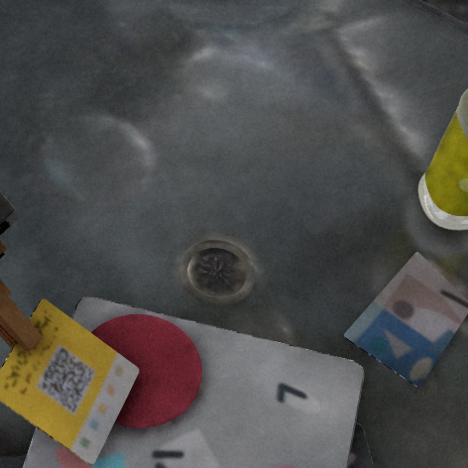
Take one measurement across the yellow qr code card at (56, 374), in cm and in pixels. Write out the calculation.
Actual size ≈ 8.4 cm
Endpoints: (14, 345), (116, 417)
Size in the image = √((116 - 14)² + (417 - 345)²) = 125 px
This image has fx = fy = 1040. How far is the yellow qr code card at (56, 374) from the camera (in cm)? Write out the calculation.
Distance from the camera = focal length × actual size / size in the image = 1040 × 8.4 / 125 = 69.9 cm
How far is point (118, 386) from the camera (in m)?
0.704
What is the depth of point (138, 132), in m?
0.926
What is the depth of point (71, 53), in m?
0.973
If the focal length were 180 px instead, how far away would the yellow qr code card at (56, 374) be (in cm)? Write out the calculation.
Distance from the camera = focal length × actual size / size in the image = 180 × 8.4 / 125 = 12.1 cm
